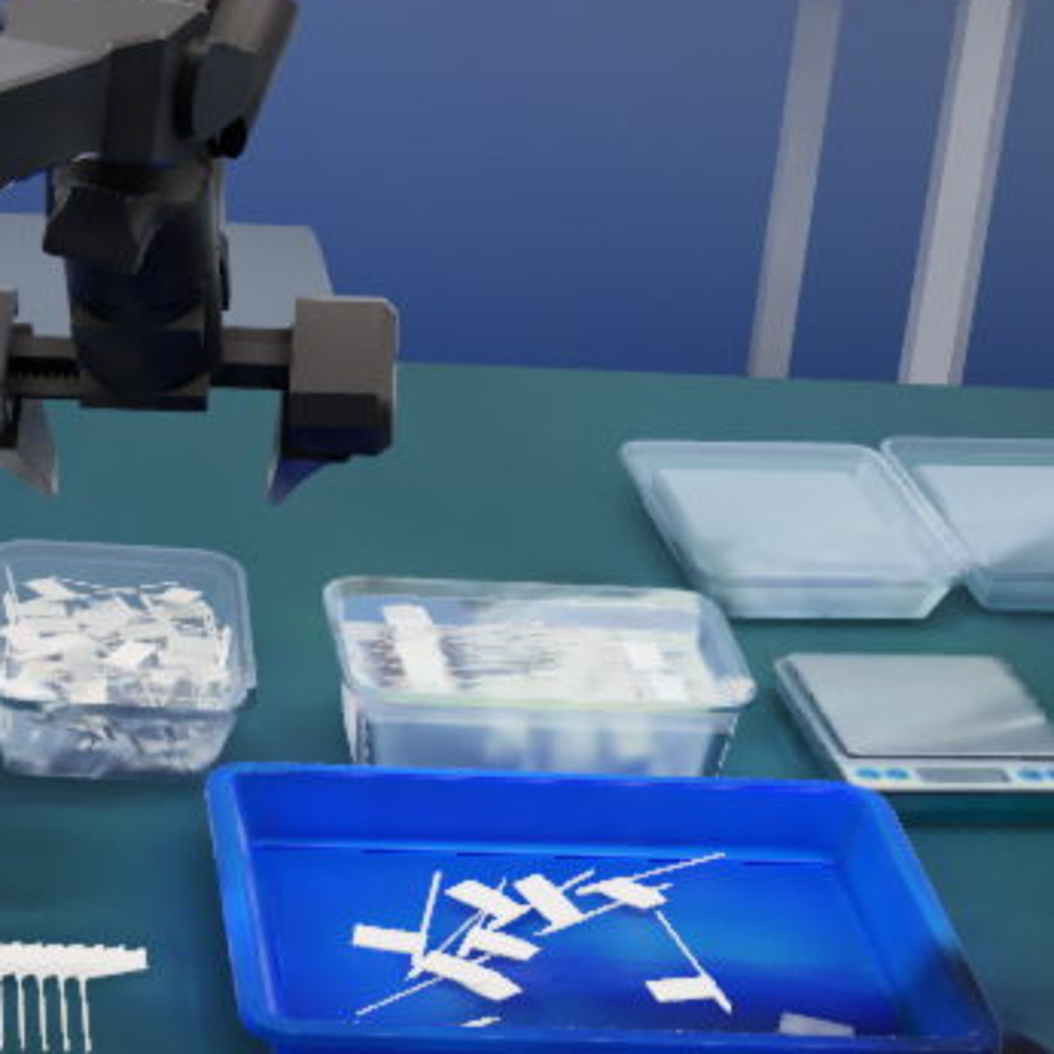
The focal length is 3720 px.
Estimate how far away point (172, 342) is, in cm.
136.5
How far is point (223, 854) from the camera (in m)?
1.55
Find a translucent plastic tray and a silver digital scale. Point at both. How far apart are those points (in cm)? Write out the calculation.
Translucent plastic tray: pixel (723, 525), depth ≈ 192.8 cm
Silver digital scale: pixel (985, 769), depth ≈ 169.8 cm
Difference in the image plane ≈ 13.8 cm
Depth difference = 192.8 − 169.8 = 23.0 cm
Total distance = √(difference in the image plane² + depth difference²) = √(13.8² + 23.0²) = 26.8 cm
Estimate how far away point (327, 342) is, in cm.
140.7
